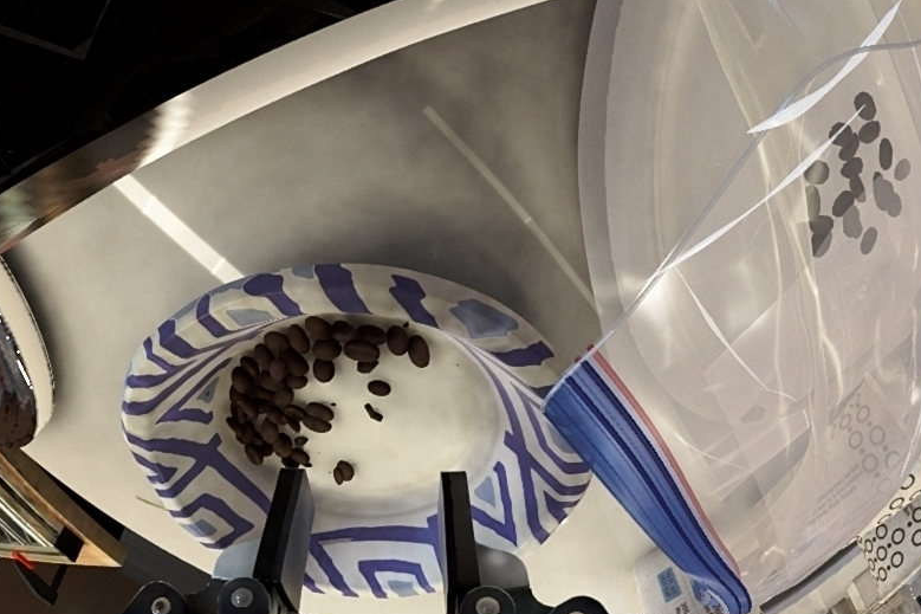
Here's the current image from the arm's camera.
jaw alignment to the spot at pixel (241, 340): Left: 1.6 in; up: 1.5 in
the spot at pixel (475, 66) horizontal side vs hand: Right
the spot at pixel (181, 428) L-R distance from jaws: Left: 2.6 in
